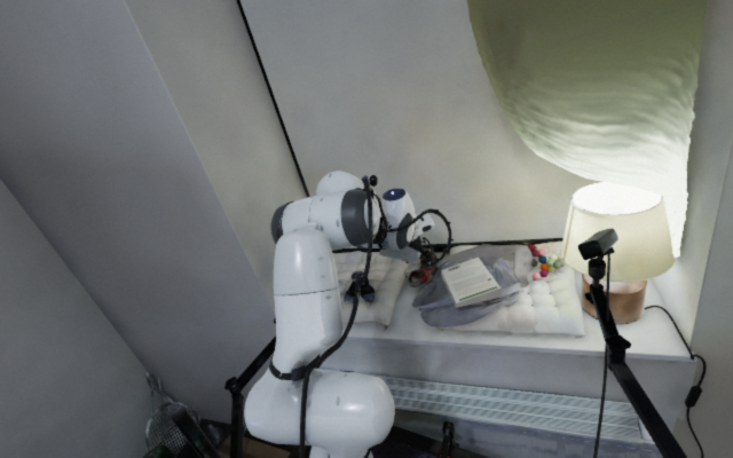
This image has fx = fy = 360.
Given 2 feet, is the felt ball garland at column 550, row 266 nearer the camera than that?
No.

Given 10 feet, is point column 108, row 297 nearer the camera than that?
Yes.

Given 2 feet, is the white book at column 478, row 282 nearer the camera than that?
No.

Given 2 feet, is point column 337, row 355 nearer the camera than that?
No.

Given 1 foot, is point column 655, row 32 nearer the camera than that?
No.

